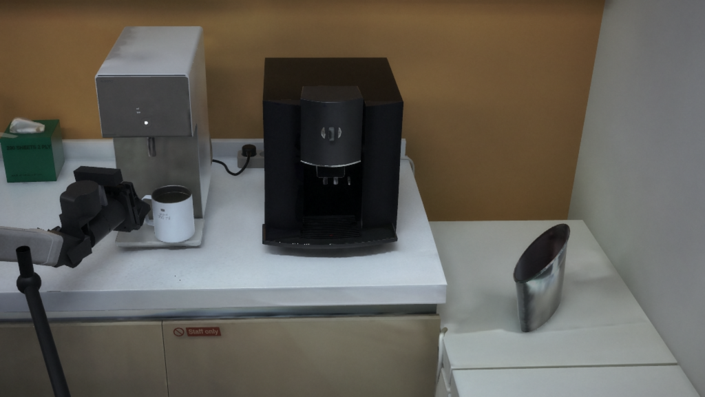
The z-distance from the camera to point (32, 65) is 6.6 ft.
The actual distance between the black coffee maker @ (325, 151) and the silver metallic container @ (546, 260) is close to 1.9 ft.
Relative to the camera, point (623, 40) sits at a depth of 6.3 ft.
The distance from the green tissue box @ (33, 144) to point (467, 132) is 3.6 ft.
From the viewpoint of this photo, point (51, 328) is 5.4 ft away.
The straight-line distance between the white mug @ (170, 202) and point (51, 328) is 1.1 ft.
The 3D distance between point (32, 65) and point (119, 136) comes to 1.8 ft.
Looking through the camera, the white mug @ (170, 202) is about 5.7 ft away.
